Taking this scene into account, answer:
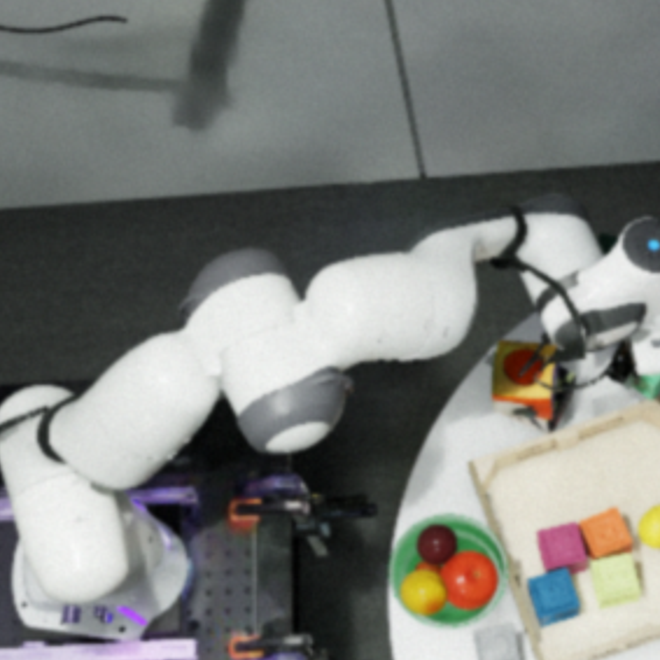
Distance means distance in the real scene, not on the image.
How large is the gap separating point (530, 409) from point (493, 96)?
95.7 cm

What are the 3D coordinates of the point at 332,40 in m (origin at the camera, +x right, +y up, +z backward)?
(0.006, 0.464, -2.953)

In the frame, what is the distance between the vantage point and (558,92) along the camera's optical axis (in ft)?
10.21

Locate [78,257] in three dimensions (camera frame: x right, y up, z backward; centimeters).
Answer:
(-47.0, 13.3, -344.4)

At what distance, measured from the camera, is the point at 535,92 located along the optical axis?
311.0 centimetres

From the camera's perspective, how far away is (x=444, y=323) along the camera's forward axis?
6.041ft

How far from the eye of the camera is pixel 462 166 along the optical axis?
336.1cm

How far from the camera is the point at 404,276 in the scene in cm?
182.3

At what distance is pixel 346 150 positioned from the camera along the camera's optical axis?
10.815 feet

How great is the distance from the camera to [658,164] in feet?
11.01

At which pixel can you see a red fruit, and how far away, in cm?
(474, 570), 228.7 cm

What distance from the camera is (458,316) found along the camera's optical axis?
185.1cm
